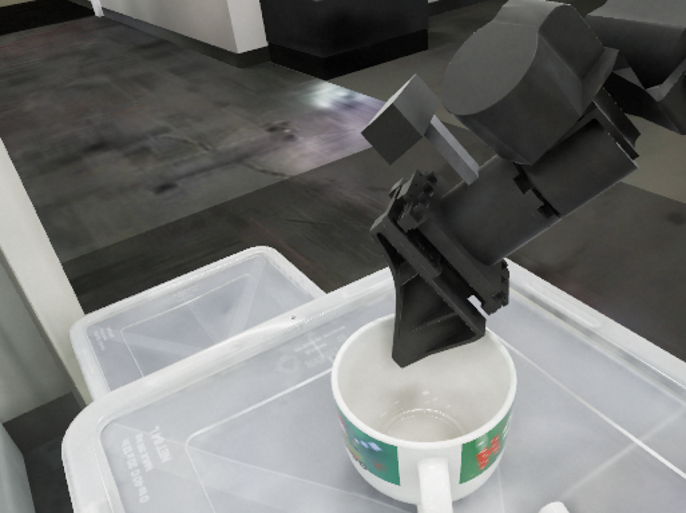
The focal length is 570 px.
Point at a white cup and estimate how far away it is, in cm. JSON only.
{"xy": [445, 414], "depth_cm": 44.3}
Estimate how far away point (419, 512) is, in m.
0.38
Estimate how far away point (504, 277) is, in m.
0.38
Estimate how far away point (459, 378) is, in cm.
44.0
